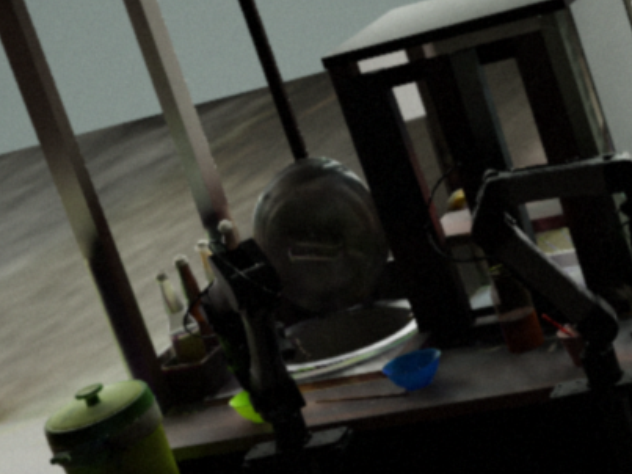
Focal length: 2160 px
Q: depth from camera for point 127,415
1. 2.86 m
2. 4.21 m
A: 2
Q: Estimate how far from the lens the blue bowl near 419,377 is.
1. 2.01 m
2. 4.20 m
3. 6.06 m
4. 2.91 m
A: 2
Q: Depth to point 195,410, please.
1. 4.60 m
2. 7.42 m
A: 1
Q: In this picture, how far from the camera is point 181,358?
1. 21.09 m
2. 2.18 m
3. 4.64 m
4. 9.89 m
A: 3
Q: Distance from camera: which is greater, point 243,267 or point 309,160?
1. point 243,267
2. point 309,160
A: 2
